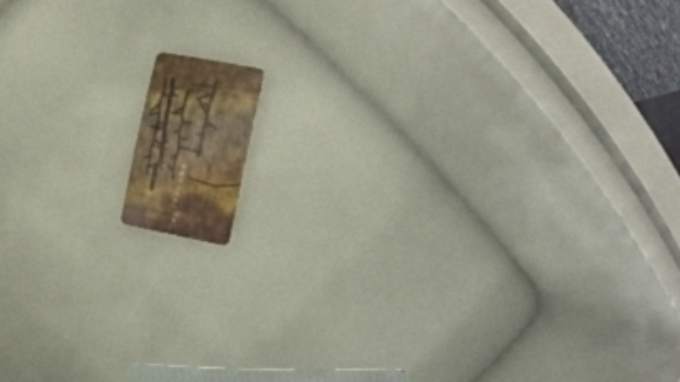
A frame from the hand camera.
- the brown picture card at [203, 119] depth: 216 millimetres
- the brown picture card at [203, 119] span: 85 millimetres
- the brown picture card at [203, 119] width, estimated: 54 millimetres
